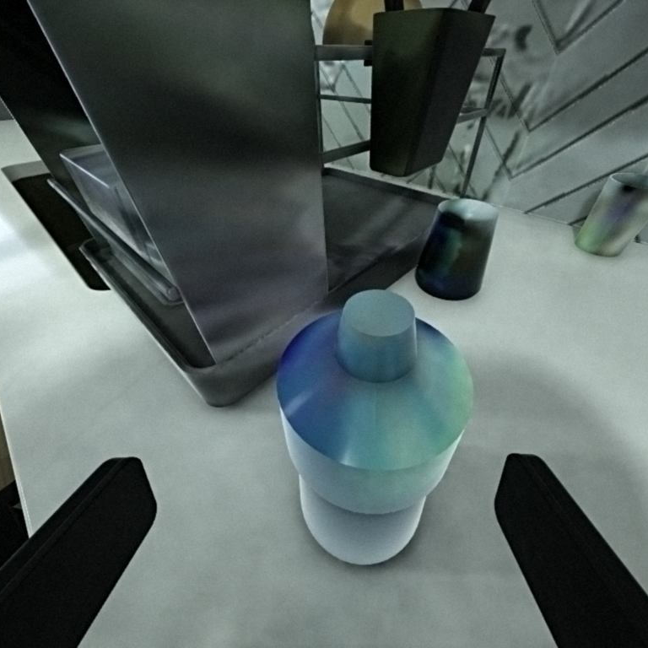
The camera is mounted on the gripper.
Need to align with the cutlery cup at pixel x=440, y=52: what's my horizontal and vertical correction?
Options: 0.053 meters left and 0.135 meters down | 0.053 meters left and 0.135 meters up | 0.053 meters right and 0.135 meters up | 0.053 meters right and 0.135 meters down
-> 0.053 meters right and 0.135 meters up
Estimate the sideways and vertical offset of the dark cup at pixel x=471, y=222 from the gripper's line of sight.
Options: 0.119 meters left and 0.051 meters down | 0.119 meters right and 0.051 meters down | 0.119 meters left and 0.051 meters up | 0.119 meters right and 0.051 meters up
-> 0.119 meters right and 0.051 meters up
Is the dark cup at pixel x=471, y=222 beyond where the jaws end up after a 0.15 meters advance along their pointing direction?
Options: No | Yes
-> Yes
In the left-right direction, how far is point x=187, y=520 from the fingers?
Options: 0.086 meters left | 0.086 meters right
-> 0.086 meters left
does the gripper need to shift right to line up with point x=99, y=256
Options: No | Yes
-> No
Could you estimate how far the cutlery cup at pixel x=440, y=52 is from the camera?
Options: 0.255 meters | 0.141 meters
-> 0.141 meters
